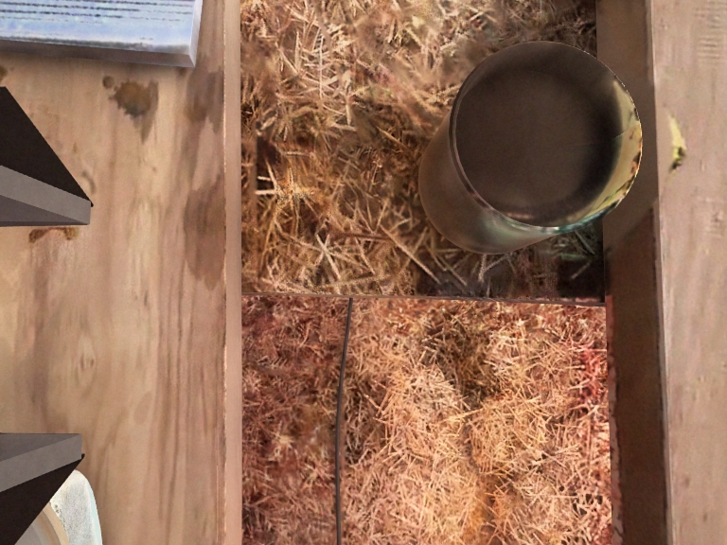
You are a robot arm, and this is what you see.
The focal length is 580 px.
the spot at pixel x=25, y=195 distance from lens = 5 inches
the dark grey cord at x=344, y=355 camera distance = 41 inches
depth of the spot at pixel x=420, y=185 = 14 inches
which farther the spot at pixel x=49, y=456 vs the spot at pixel x=308, y=475 = The spot at pixel x=308, y=475
the spot at pixel x=528, y=511 range from camera = 42 inches
the spot at pixel x=436, y=418 z-depth = 40 inches
Euclidean the spot at pixel x=601, y=57–the spot at pixel x=25, y=195 = 14 inches
